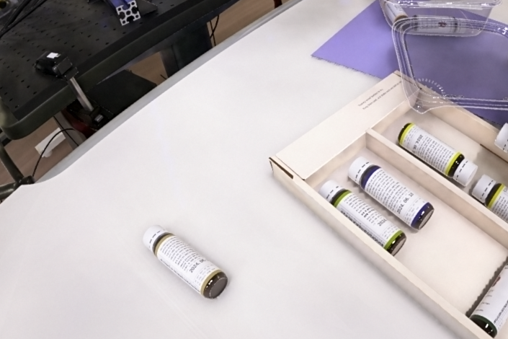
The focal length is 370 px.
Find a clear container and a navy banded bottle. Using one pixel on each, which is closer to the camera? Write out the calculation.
Clear container: at (476, 65), depth ≈ 35.4 cm
Navy banded bottle: at (417, 216), depth ≈ 26.6 cm
Compare the depths: 26.6 < 35.4
Closer: navy banded bottle
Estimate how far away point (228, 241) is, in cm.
30.1
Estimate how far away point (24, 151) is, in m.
1.573
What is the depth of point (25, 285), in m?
0.288
